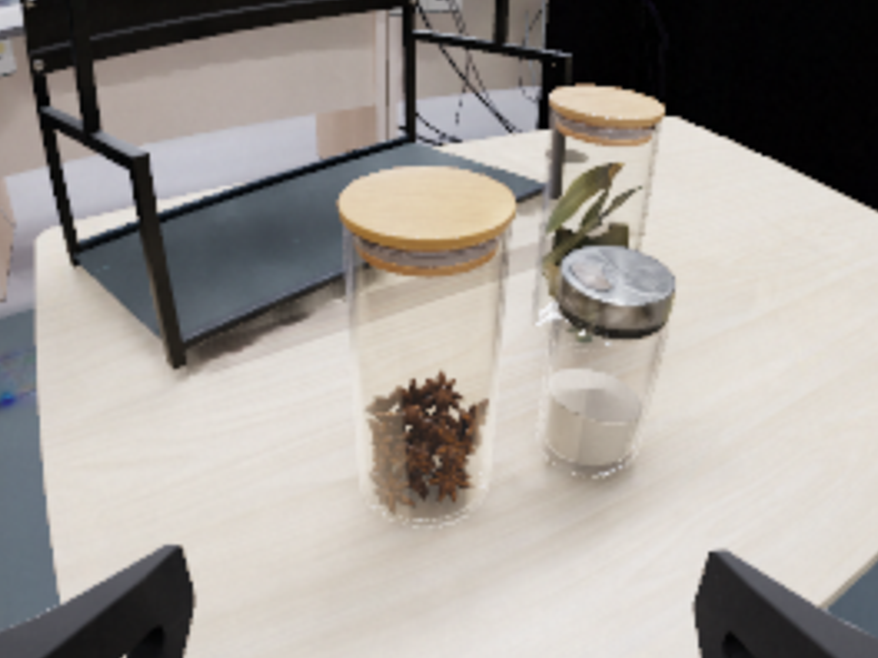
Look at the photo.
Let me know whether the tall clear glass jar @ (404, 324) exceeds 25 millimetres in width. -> Yes.
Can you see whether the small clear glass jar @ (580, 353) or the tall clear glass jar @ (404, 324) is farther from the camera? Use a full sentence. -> Given the small clear glass jar @ (580, 353) and the tall clear glass jar @ (404, 324), the farther one from the lens is the small clear glass jar.
